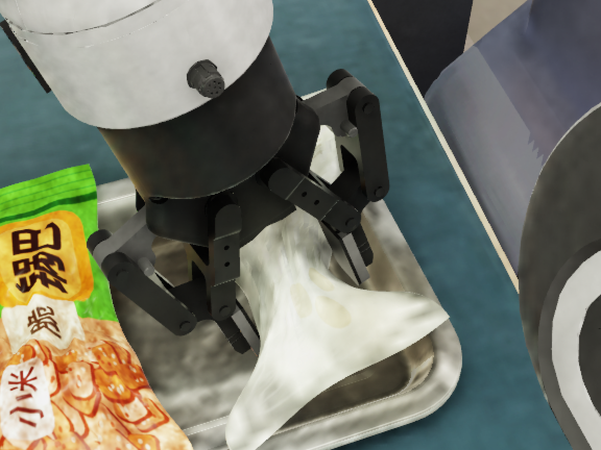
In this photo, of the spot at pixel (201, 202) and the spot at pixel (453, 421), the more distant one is the spot at pixel (453, 421).
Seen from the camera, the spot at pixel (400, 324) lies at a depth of 51.8 centimetres.
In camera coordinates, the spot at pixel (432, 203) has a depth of 63.7 centimetres.
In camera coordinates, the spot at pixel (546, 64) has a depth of 89.9 centimetres.
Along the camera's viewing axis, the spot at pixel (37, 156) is 65.1 centimetres out.
